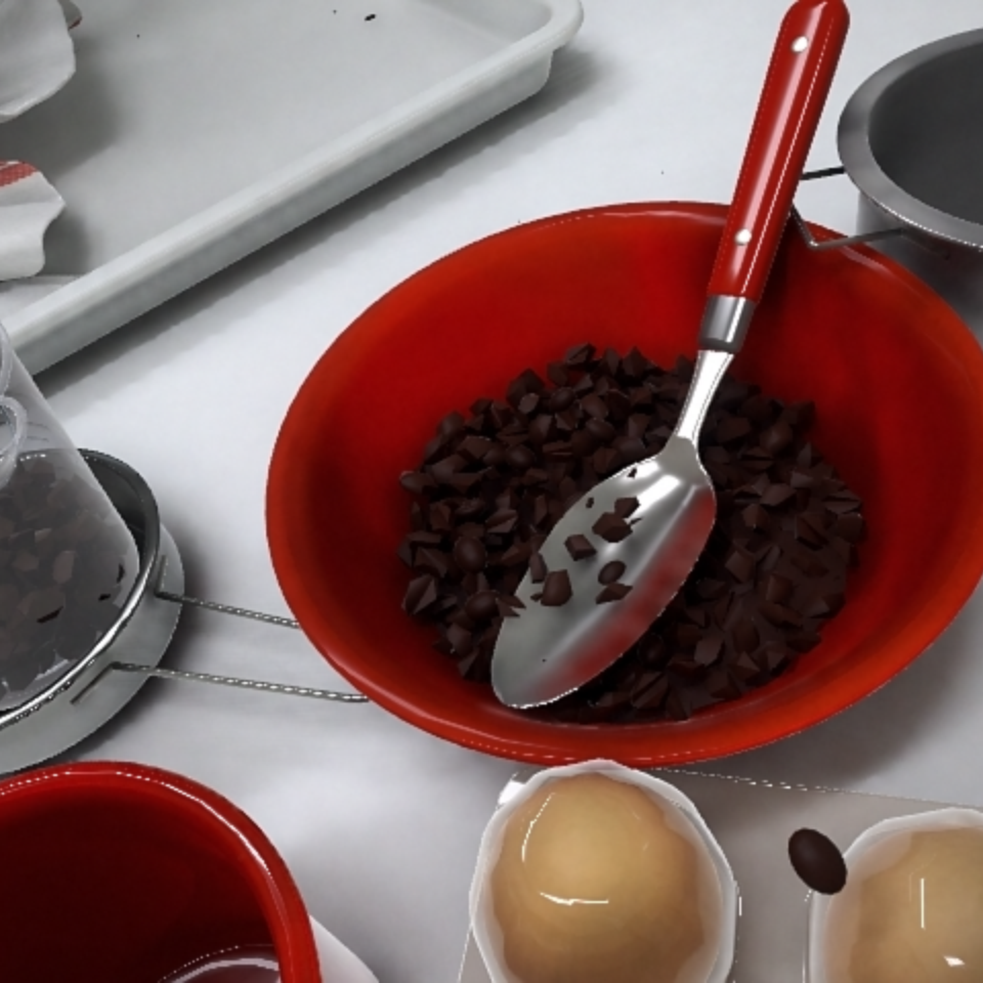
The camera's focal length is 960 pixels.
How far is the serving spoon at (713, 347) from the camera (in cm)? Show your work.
Actual size ≈ 16.0 cm
Endpoints: (548, 702), (823, 112)
Apparent size = √((823 - 548)² + (702 - 112)²) = 651 px
Depth = focal length × actual size / apparent size = 960 × 16.0 / 651 = 23.6 cm
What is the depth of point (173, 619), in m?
0.267
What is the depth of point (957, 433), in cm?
20.4
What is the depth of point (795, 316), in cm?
25.4
